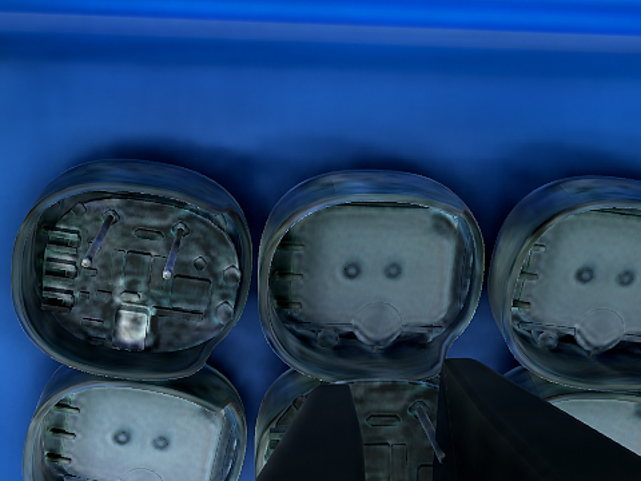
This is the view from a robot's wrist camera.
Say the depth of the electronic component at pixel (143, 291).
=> About 121 mm.
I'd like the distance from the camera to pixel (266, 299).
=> 118 mm, roughly.
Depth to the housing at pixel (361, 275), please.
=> The camera is 125 mm from the housing at pixel (361, 275).
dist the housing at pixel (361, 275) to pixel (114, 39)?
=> It's about 42 mm.
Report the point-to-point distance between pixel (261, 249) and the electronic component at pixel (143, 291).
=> About 16 mm apart.
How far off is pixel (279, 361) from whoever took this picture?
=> The depth is 134 mm.
